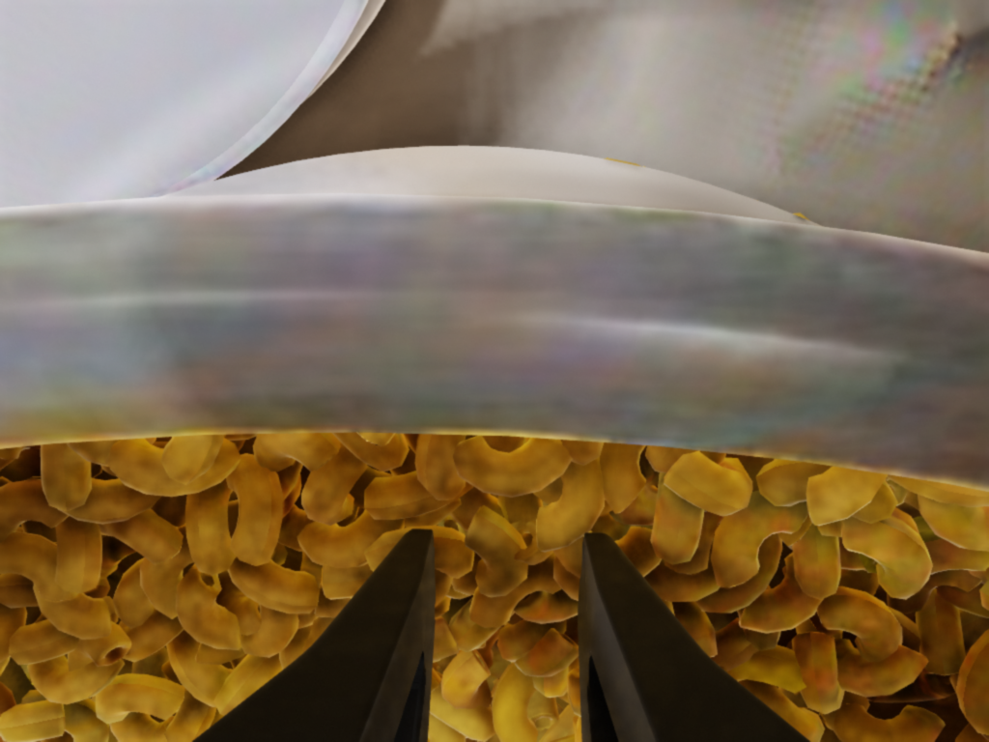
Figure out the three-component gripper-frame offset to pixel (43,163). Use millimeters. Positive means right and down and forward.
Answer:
[-54, -47, 15]
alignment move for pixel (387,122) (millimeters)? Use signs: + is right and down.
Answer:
[-18, -44]
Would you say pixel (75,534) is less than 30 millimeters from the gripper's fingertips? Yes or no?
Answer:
No
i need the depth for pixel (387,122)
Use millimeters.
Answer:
134
